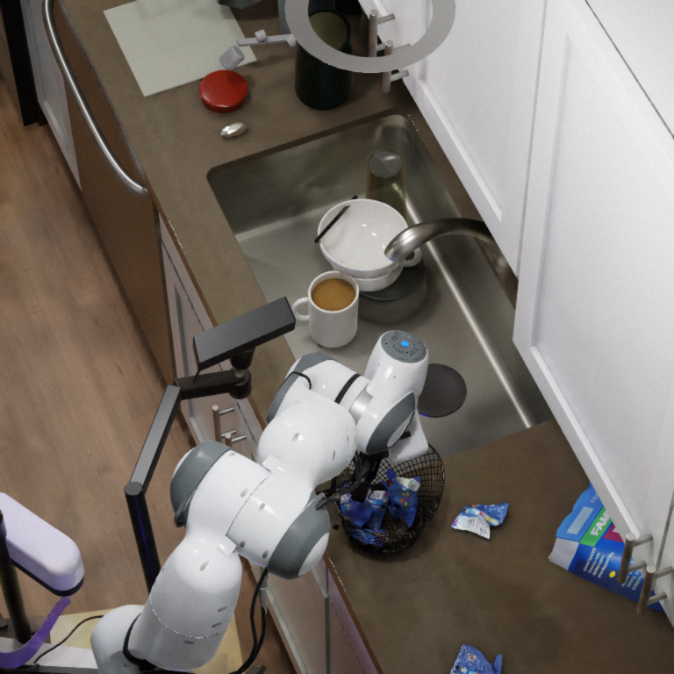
Please give distance of the point at x=417, y=618 from the white bowl at x=366, y=229.
[A] 2.26 m [B] 1.37 m [C] 0.83 m [D] 3.73 m
Answer: C
How far into the scene is the white cup at x=326, y=305, counting from the camera?
[A] 1.66 m [B] 2.57 m [C] 3.98 m
Answer: C
Given 8 m, is the point at x=77, y=635 nearer the camera than that?
[A] Yes [B] No
Answer: A
For this image, determine the depth of the point at x=368, y=419.
[A] 1.56 m [B] 1.08 m [C] 2.24 m [D] 3.21 m
Answer: D
